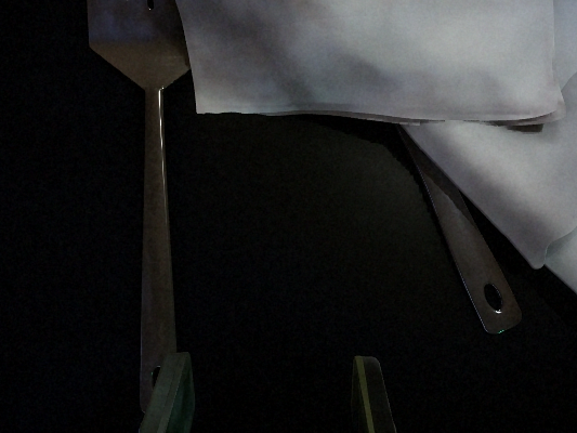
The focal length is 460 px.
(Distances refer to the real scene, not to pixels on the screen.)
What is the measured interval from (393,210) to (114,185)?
0.446ft

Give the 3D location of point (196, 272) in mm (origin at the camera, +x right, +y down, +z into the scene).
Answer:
(-45, 27, 221)

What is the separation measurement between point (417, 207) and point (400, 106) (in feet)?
0.164

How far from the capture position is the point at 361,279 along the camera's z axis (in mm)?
219

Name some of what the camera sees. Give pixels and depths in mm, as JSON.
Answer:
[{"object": "slotted metal utensil", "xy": [139, 39], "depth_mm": 221}]

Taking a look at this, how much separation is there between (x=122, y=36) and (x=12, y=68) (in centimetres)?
5.8

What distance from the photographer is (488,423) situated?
0.217m

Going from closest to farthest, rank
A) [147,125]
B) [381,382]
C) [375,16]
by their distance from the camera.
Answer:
[381,382], [375,16], [147,125]

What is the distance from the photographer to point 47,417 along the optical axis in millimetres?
222

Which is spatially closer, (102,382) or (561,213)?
(561,213)

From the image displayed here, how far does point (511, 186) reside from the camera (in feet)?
0.641

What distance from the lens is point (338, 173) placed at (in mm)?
220

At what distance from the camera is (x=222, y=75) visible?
0.704 feet

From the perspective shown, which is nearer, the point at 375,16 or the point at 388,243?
the point at 375,16

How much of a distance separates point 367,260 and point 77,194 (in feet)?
0.474

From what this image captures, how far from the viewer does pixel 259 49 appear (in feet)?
0.651

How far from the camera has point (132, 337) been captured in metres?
0.222

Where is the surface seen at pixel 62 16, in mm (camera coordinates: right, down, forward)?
(-111, -98, 225)
